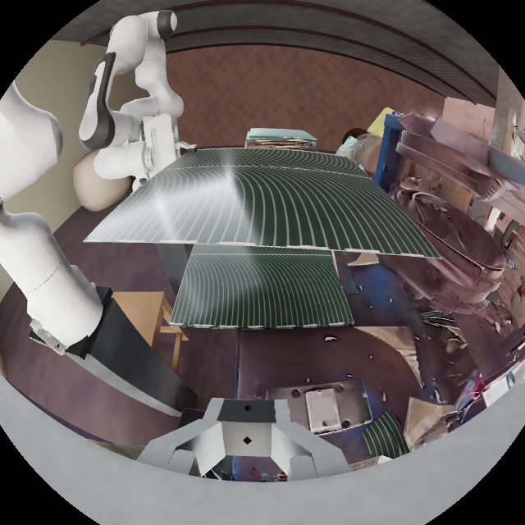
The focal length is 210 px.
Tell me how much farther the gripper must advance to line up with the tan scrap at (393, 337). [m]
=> Around 0.297 m
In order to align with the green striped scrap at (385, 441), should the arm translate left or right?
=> Right
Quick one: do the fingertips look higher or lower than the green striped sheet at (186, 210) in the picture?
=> Lower
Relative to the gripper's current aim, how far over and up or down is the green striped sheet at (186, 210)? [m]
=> 0.072 m to the left / 0.122 m up
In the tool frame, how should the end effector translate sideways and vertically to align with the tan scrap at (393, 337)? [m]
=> 0.276 m to the right / 0.075 m down
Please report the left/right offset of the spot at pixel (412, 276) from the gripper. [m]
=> 0.267 m to the right
